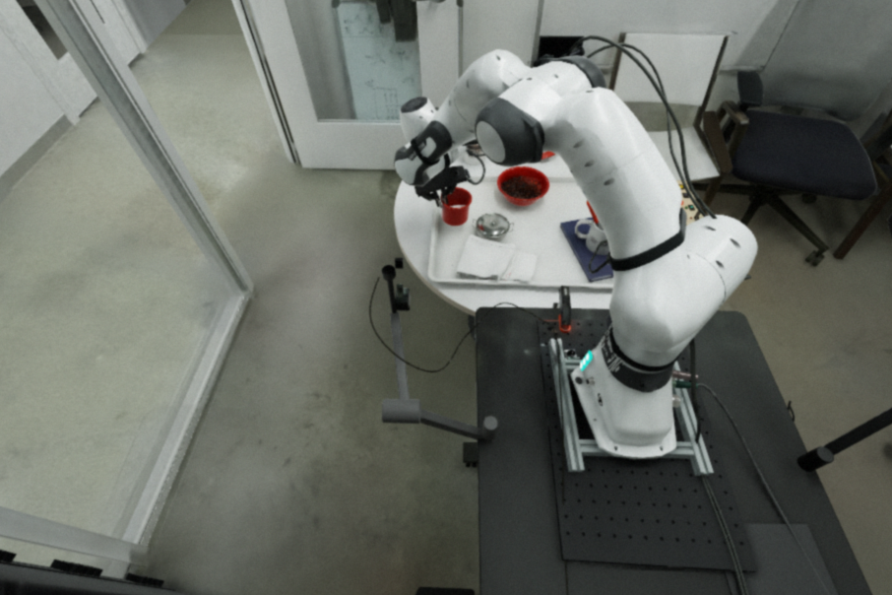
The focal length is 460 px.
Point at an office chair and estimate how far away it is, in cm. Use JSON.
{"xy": [853, 42], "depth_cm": 185.9}
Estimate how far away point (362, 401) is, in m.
1.867
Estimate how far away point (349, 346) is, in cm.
202.7
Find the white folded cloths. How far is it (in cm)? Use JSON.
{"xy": [482, 261], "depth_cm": 131.8}
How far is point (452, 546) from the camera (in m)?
1.539
